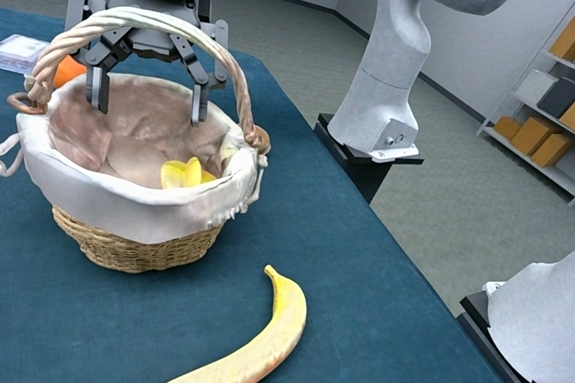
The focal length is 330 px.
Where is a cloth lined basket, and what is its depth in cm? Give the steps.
Position in the image: (158, 231)
Edges: (58, 223), (223, 47)
Size in the image = √((223 − 58)² + (223 − 47)²) = 241 px
Real size ≈ 20.6 cm
Depth = focal length × real size / size in the image = 330 × 20.6 / 241 = 28.2 cm
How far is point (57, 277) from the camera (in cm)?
31.3
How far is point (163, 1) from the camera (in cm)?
31.2
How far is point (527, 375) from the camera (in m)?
0.392
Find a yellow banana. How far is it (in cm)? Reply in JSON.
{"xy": [255, 358], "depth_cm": 27.5}
